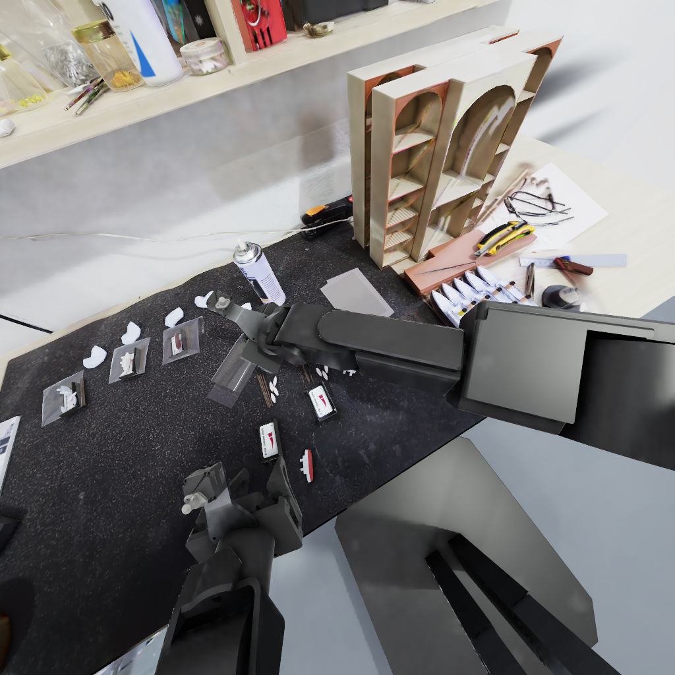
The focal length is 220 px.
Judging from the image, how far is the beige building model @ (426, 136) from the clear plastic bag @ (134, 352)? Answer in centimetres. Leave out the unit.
68.9

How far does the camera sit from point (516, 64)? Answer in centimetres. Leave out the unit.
28.0

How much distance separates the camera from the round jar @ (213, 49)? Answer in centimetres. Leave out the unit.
25.5

